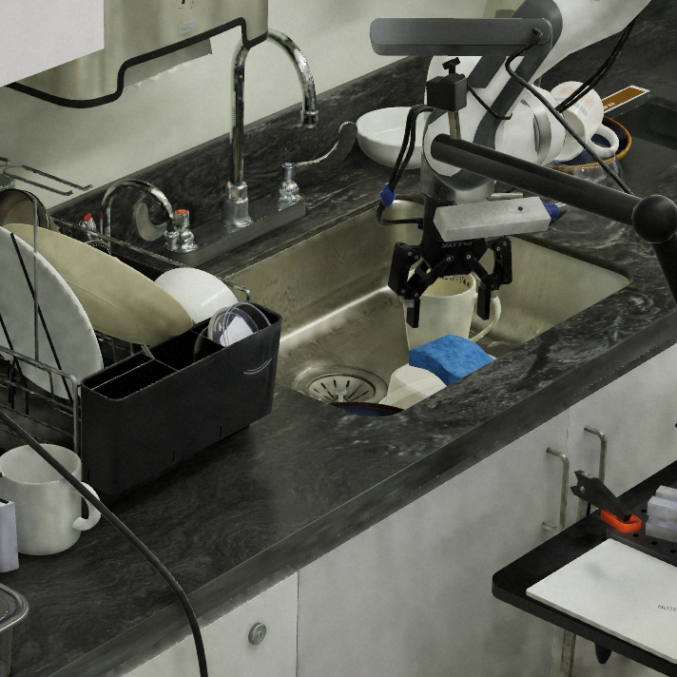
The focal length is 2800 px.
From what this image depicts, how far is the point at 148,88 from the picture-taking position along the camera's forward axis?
345.6 centimetres

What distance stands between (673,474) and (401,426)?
0.369 metres

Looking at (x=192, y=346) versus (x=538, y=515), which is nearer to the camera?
(x=192, y=346)

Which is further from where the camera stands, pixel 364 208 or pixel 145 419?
pixel 364 208

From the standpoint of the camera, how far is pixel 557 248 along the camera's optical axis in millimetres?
3568

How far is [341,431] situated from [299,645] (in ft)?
0.844

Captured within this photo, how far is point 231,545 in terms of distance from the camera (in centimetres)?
288.2

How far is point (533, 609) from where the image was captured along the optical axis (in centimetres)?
303.5

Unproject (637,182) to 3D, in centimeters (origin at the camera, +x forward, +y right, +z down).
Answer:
(375.0, 40.0, -20.9)

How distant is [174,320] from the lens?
2913mm

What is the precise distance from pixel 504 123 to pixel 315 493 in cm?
46.7

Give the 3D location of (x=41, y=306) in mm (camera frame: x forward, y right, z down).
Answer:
(2930, -311, -33)

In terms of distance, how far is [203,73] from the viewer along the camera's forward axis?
3.531m

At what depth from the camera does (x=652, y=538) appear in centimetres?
312.9

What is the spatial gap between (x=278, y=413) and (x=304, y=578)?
0.251m

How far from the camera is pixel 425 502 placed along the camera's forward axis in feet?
10.174
